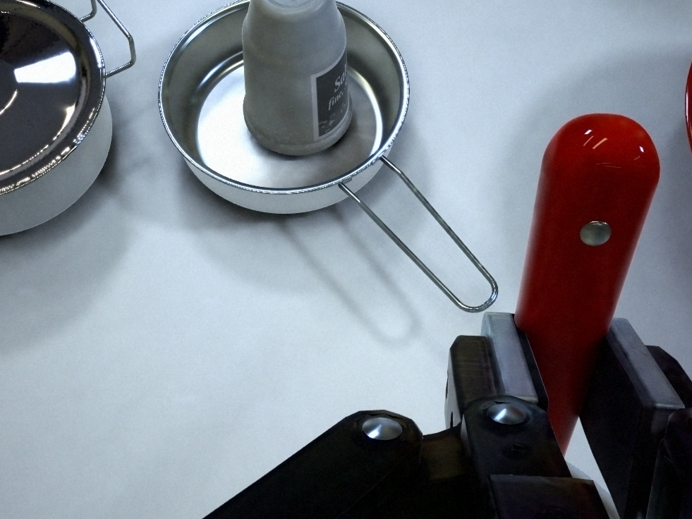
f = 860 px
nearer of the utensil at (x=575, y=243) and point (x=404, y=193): the utensil at (x=575, y=243)
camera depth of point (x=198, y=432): 303 mm
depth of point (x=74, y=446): 300 mm
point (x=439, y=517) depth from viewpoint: 117 mm
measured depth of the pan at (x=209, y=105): 366 mm
